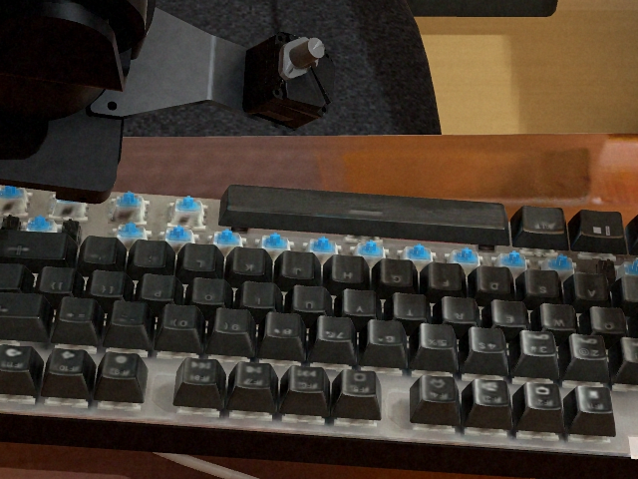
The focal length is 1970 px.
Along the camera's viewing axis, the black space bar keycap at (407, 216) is 0.800 m out.
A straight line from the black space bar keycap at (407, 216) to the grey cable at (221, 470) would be 0.138 m long.
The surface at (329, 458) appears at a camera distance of 0.727 m.
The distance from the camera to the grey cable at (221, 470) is 0.729 m.
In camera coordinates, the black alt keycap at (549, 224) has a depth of 0.803 m.
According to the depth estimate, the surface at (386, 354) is 0.740 m from the camera.
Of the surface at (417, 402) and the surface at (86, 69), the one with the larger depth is the surface at (417, 402).
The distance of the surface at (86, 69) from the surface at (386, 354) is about 0.184 m.
